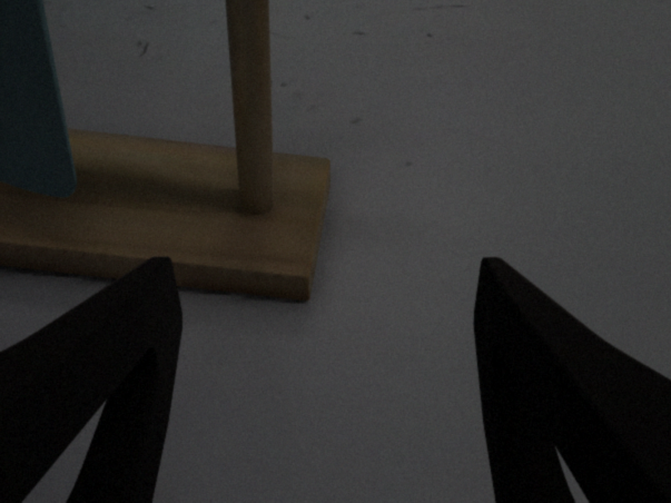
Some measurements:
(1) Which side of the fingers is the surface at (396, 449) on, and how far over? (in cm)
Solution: right: 1.9 centimetres
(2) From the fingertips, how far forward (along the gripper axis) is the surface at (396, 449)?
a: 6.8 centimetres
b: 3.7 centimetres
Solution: a
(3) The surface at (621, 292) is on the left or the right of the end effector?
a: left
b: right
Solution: b
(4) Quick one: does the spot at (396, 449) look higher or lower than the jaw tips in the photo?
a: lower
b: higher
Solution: a
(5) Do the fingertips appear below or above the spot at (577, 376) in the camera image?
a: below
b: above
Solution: b
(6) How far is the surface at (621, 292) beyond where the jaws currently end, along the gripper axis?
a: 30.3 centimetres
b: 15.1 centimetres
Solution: b
